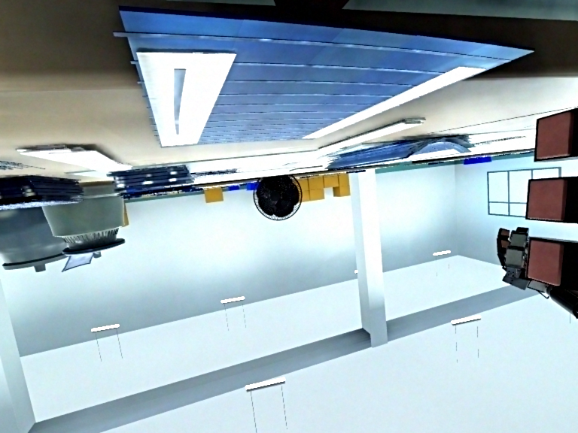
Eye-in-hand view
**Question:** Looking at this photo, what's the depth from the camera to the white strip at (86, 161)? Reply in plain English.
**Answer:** The camera is 0.265 m from the white strip at (86, 161).

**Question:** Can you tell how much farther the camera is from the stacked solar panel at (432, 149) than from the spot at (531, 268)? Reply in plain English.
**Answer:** By about 0.346 m.

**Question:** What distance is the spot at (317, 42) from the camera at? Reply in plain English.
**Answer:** 0.092 m, roughly.

